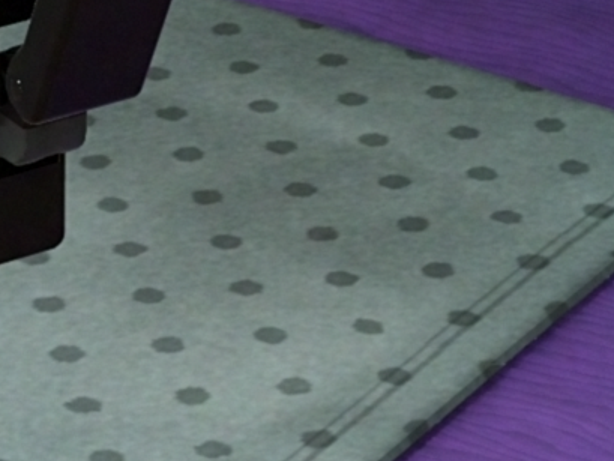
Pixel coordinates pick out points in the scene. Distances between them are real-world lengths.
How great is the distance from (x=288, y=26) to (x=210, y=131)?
0.234ft

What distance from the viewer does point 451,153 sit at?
1.12 meters

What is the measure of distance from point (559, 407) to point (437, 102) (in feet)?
0.52

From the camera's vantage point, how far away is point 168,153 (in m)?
1.12

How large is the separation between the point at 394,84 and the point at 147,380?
0.589 ft

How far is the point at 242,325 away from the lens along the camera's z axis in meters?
1.04

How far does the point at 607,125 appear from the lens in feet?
3.75

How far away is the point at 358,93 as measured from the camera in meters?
1.16

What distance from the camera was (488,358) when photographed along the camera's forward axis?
1.03 meters

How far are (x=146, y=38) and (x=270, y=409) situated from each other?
0.17 metres

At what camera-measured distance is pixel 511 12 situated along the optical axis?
1.22 metres

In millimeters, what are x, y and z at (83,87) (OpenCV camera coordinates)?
(-46, -30, 855)

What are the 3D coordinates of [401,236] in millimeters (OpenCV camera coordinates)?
(25, 2, 1081)

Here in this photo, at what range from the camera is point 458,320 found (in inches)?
41.06

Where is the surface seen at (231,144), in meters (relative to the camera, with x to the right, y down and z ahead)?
(-0.020, -0.023, 1.126)

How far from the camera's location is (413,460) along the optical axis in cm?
99.1
